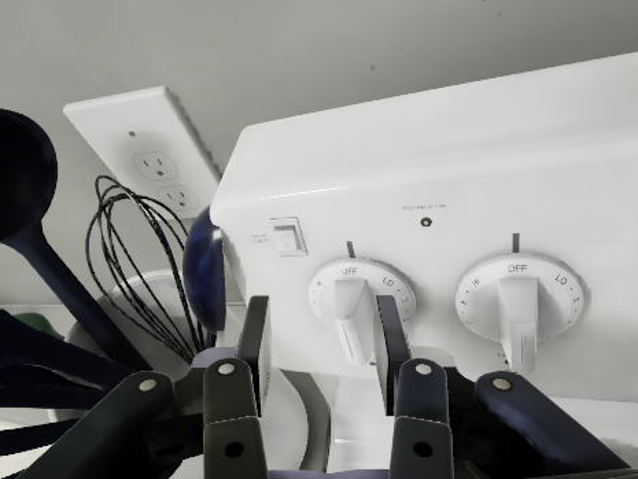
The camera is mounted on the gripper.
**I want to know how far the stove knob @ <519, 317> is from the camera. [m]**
0.186 m.

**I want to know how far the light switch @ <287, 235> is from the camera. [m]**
0.222 m.

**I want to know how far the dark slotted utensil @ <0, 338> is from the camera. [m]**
0.190 m.

